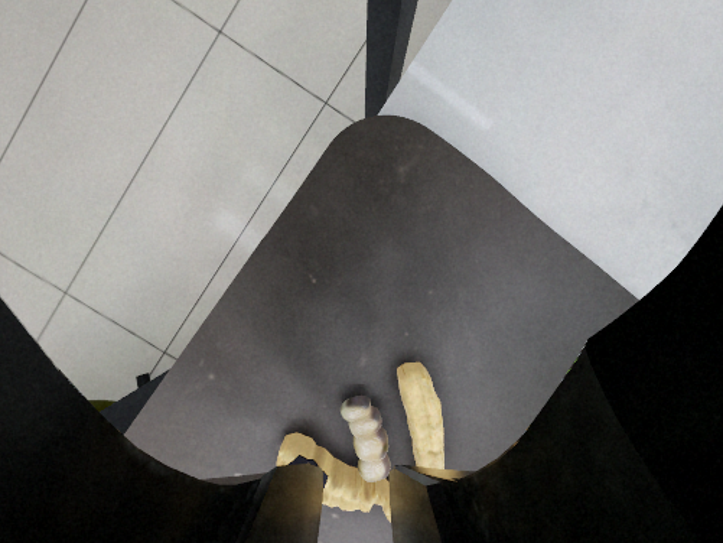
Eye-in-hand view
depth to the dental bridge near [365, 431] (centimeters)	9.7
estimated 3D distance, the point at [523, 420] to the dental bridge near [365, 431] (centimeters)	6.8
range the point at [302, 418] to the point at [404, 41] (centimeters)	43.2
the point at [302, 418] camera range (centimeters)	10.5
